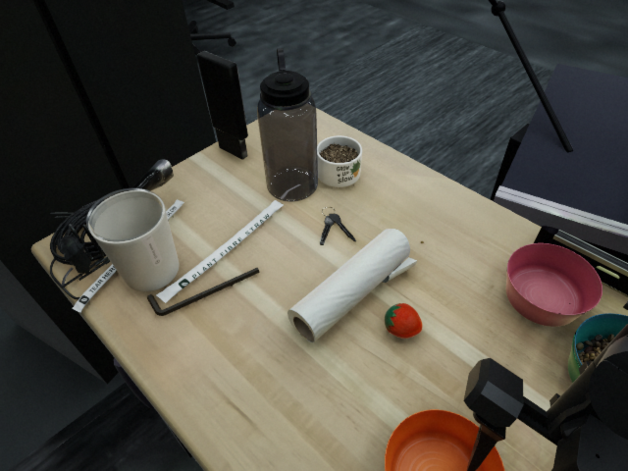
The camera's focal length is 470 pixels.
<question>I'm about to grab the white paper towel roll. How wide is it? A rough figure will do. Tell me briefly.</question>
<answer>It's about 5 cm across.</answer>
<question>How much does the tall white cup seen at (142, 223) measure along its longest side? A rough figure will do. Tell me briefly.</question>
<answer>That's around 15 cm.</answer>
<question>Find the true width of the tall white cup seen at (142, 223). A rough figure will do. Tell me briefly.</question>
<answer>Around 9 cm, I'd say.</answer>
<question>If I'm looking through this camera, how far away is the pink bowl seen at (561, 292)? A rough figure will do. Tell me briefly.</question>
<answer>The pink bowl seen at (561, 292) sits about 66 cm away.</answer>
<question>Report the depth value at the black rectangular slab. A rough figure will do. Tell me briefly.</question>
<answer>That's 81 cm.</answer>
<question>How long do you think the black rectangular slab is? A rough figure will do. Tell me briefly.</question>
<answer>close to 19 cm</answer>
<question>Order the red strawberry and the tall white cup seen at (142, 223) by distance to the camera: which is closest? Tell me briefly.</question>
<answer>The red strawberry is in front.</answer>
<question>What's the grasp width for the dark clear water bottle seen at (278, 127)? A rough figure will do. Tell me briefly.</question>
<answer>It measures about 9 cm.</answer>
